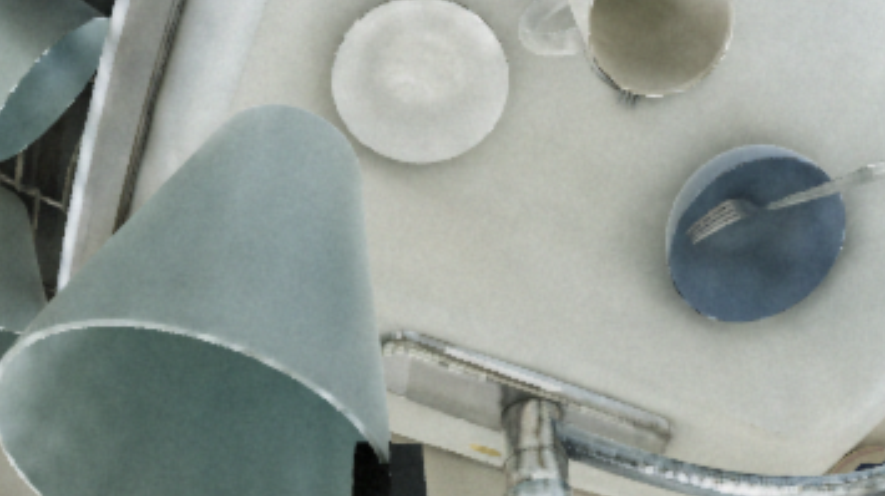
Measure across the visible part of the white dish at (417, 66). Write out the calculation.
True size ≈ 13.7 cm
Edge pixels: (331, 78), (508, 78)
Size in the image = 508 - 331 = 177 px
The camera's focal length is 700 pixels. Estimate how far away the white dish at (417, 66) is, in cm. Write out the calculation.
Depth = focal length × true size / size in the image = 700 × 13.7 / 177 = 54.2 cm
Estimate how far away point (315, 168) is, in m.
0.192
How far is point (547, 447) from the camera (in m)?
0.430
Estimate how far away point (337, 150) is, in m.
0.216
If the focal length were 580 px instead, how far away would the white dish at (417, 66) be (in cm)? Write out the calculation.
Depth = focal length × true size / size in the image = 580 × 13.7 / 177 = 44.9 cm
